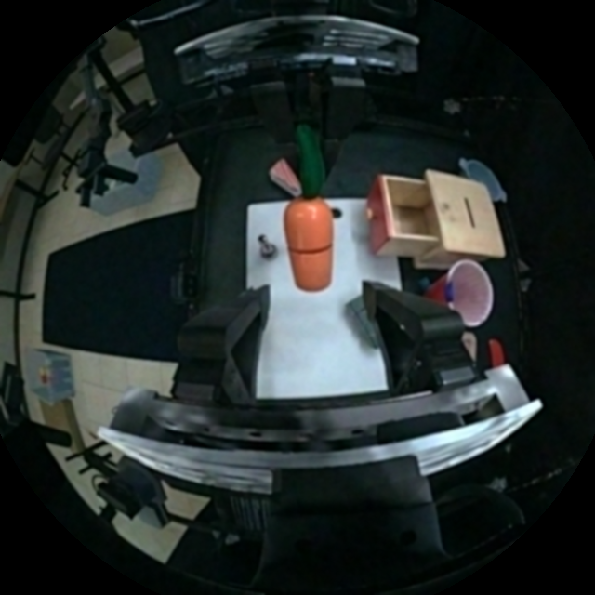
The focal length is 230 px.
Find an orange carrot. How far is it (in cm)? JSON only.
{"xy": [306, 241], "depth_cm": 16.2}
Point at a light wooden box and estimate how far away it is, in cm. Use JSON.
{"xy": [449, 227], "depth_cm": 28.0}
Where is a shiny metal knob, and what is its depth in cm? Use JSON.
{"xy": [271, 252], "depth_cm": 37.2}
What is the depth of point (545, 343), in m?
0.280
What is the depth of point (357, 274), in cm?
38.3
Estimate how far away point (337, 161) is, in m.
0.423
